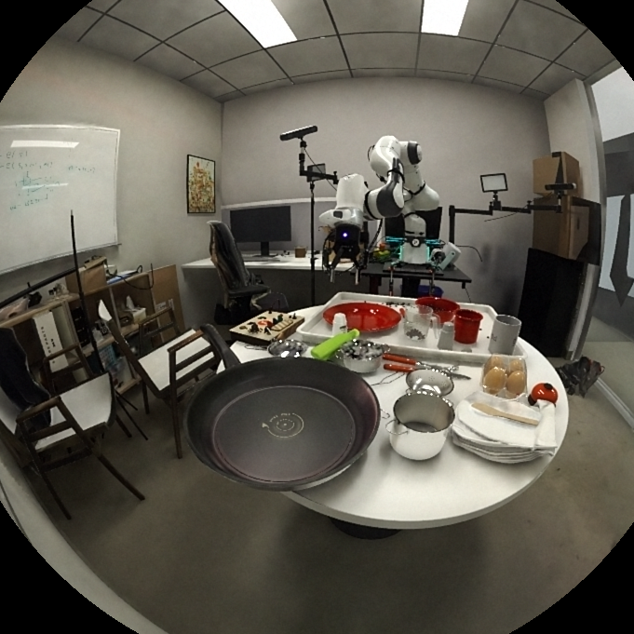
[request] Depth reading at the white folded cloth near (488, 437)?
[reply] 31.9 cm
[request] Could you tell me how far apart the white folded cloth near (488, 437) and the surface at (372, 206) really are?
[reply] 68.0 cm
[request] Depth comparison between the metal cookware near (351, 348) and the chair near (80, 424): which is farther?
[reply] the chair
